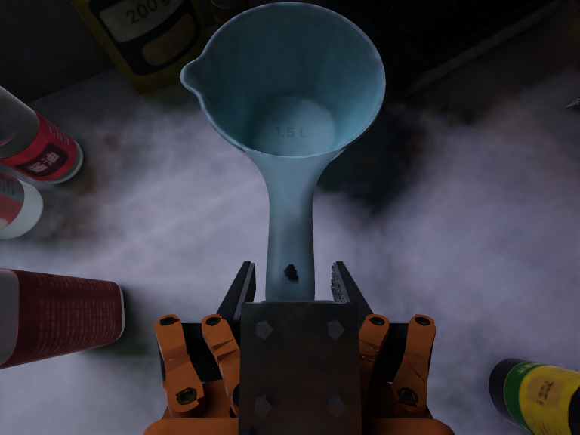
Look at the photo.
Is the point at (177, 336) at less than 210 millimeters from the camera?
Yes.
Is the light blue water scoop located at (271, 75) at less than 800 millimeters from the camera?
Yes.
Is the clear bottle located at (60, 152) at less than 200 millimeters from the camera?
No.
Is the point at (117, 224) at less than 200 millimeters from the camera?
No.
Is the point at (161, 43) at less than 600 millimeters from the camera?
Yes.
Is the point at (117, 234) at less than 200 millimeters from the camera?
No.
